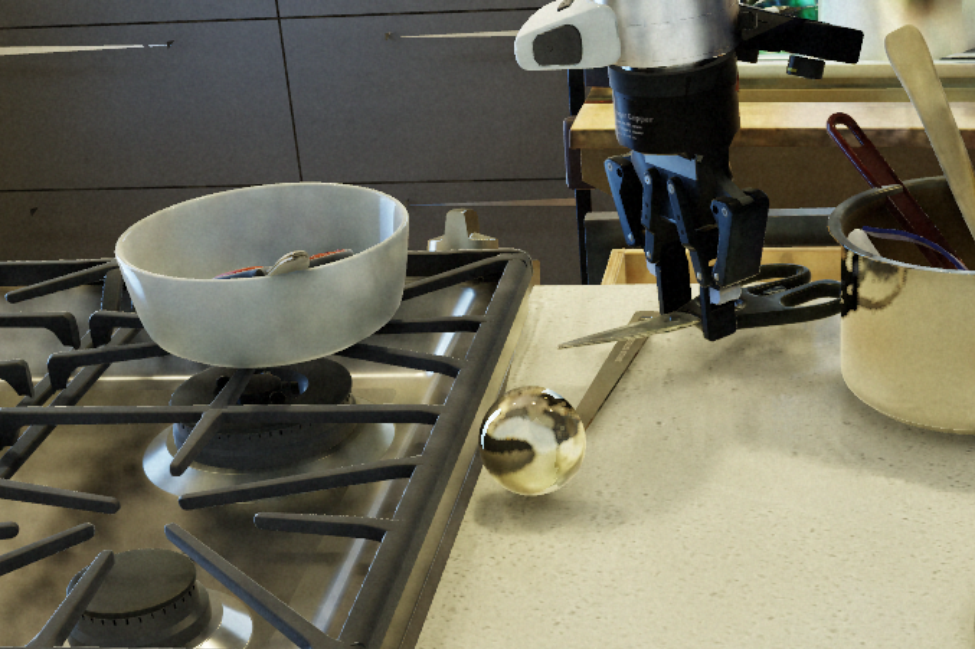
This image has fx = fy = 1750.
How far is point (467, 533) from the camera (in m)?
0.93
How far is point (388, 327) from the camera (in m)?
1.08
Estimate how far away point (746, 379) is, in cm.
108.2
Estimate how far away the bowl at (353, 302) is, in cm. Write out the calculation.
Physical size ≈ 16.4 cm
Opposite edges: (129, 295), (407, 256)
Size in pixels = √((407 - 129)² + (295 - 256)²) = 281 px
Distance from the camera = focal length × physical size / size in pixels = 1750 × 16.4 / 281 = 102.1 cm
